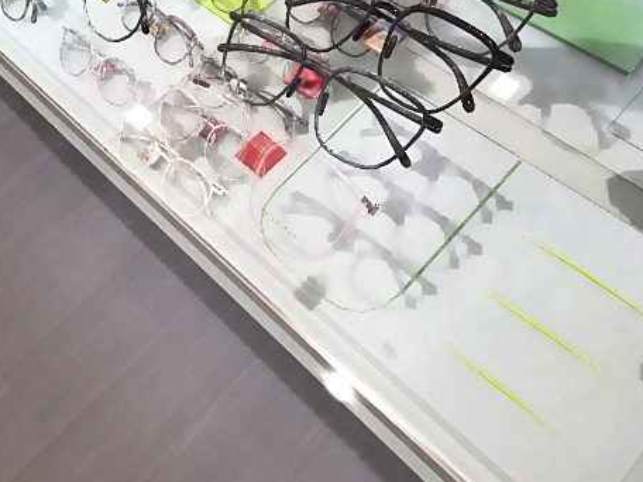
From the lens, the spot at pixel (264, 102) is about 31 centimetres away.
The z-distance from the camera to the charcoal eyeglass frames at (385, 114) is 28 centimetres.
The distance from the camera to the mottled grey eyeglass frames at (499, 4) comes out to 30 centimetres.
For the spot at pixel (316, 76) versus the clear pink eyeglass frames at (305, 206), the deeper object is the spot at pixel (316, 76).
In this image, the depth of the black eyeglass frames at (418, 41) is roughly 29 centimetres.
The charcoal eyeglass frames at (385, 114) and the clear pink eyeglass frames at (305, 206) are 6 centimetres apart.
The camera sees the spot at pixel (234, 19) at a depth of 31 centimetres.
